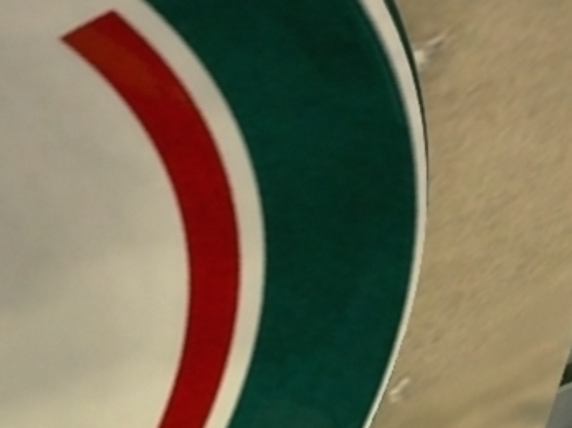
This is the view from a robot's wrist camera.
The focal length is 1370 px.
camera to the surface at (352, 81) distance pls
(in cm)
14.8cm
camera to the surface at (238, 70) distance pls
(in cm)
14.7cm
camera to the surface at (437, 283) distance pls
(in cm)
24.5cm
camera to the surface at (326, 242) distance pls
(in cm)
17.1cm
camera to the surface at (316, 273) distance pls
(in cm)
17.6cm
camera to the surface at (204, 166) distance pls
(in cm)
16.0cm
